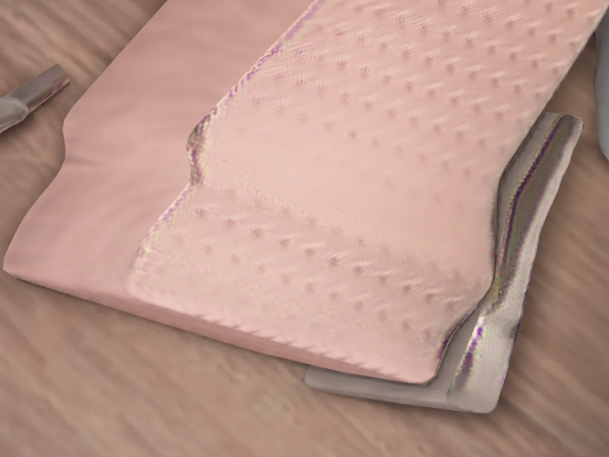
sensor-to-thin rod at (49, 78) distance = 60.8 centimeters
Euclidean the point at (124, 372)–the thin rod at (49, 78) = 8.1 centimeters
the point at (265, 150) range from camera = 57.1 centimeters
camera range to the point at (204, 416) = 58.7 centimeters
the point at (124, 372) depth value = 59.0 centimeters
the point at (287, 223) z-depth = 56.5 centimeters
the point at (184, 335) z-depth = 59.3 centimeters
